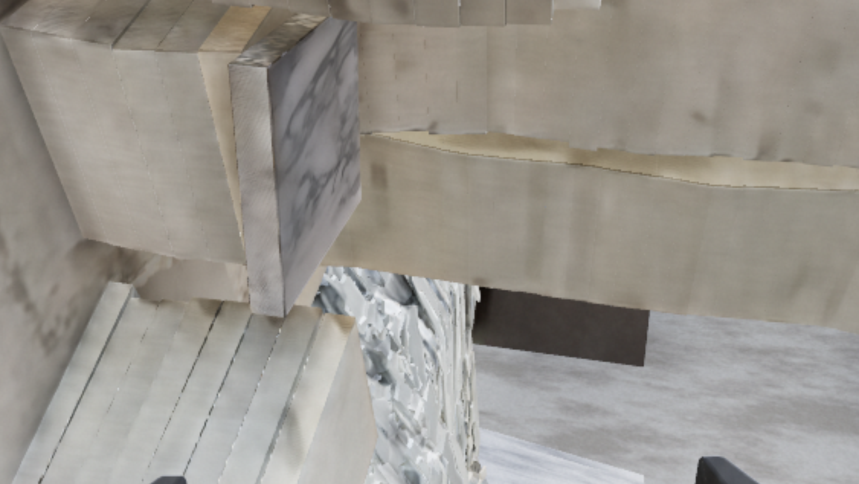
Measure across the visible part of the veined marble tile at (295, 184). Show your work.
Real size: about 10.8 cm
Edges: (292, 15), (298, 297)
Apparent size = sqrt((298 - 292)^2 + (297 - 15)^2) = 282 px
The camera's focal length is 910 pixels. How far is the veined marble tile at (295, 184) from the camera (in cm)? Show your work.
Distance = focal length * real size / apparent size = 910 * 10.8 / 282 = 34.9 cm
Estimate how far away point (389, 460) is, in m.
1.61
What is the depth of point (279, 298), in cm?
34.0
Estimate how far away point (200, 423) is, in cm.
36.4
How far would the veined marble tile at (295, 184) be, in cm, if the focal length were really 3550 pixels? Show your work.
Distance = focal length * real size / apparent size = 3550 * 10.8 / 282 = 136.0 cm
